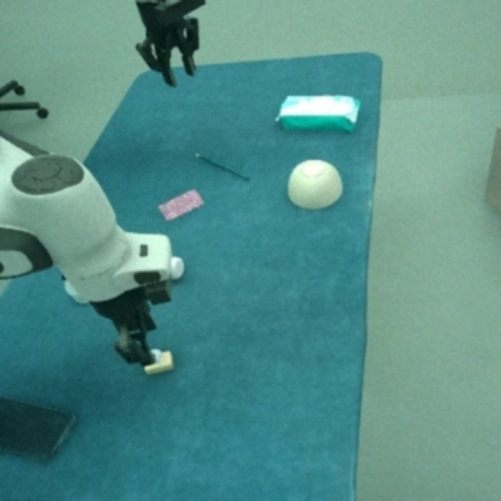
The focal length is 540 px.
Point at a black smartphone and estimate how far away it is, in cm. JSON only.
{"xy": [20, 433], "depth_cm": 80.6}
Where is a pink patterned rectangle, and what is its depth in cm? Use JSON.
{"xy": [188, 203], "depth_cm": 112.3}
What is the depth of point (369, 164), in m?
1.135
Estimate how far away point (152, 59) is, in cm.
98.3
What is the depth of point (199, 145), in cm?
126.3
